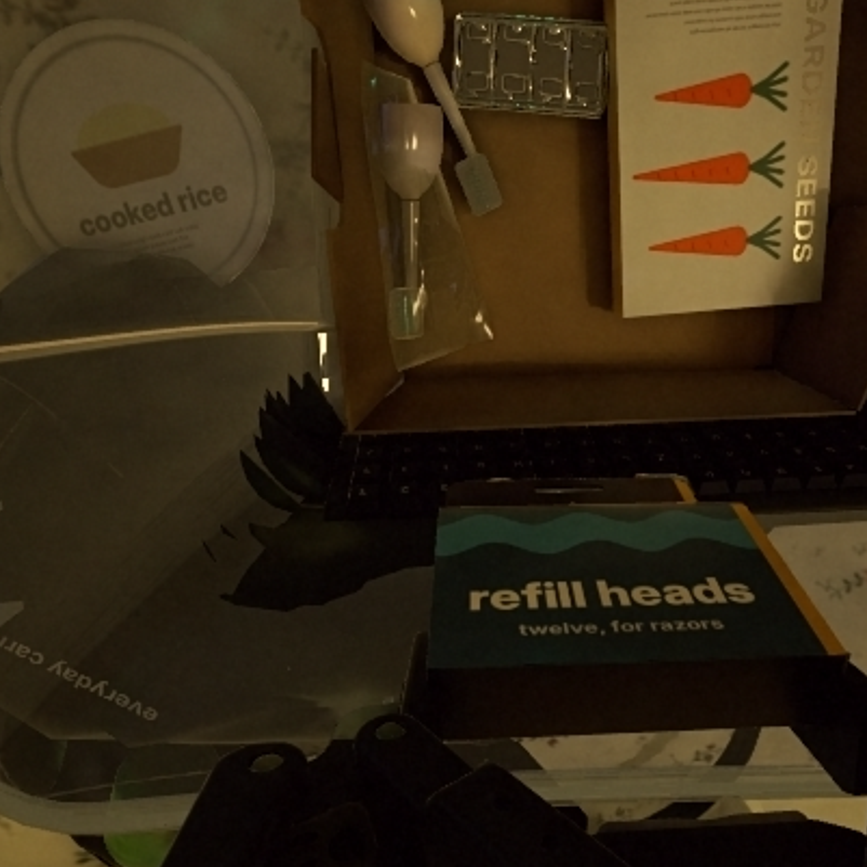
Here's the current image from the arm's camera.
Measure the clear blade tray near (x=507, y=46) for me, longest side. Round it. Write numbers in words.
eight centimetres
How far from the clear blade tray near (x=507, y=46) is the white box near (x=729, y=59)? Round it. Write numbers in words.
eleven centimetres
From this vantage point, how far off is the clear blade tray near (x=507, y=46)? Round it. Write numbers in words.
thirty-three centimetres
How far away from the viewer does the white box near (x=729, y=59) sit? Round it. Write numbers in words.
thirty-one centimetres
